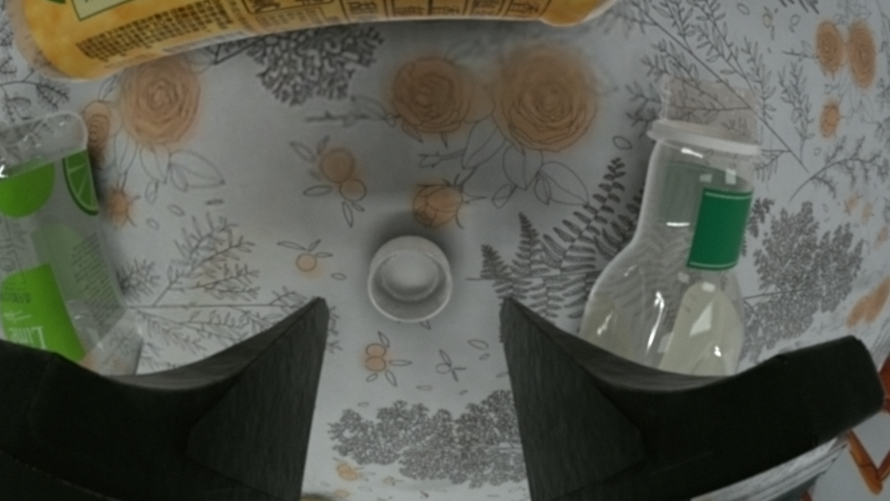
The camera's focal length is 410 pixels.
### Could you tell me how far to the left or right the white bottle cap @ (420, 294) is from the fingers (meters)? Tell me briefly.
Approximately 0.003 m to the right.

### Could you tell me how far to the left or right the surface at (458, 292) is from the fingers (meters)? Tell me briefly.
Approximately 0.019 m to the right.

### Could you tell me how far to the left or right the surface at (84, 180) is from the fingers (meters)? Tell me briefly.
Approximately 0.136 m to the left.

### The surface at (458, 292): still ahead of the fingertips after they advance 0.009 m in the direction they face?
Yep.

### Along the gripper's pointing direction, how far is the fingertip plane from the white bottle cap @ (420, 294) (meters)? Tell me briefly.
Roughly 0.017 m ahead of the tips.

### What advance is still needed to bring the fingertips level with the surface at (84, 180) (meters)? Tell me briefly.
I'd say 0.029 m.

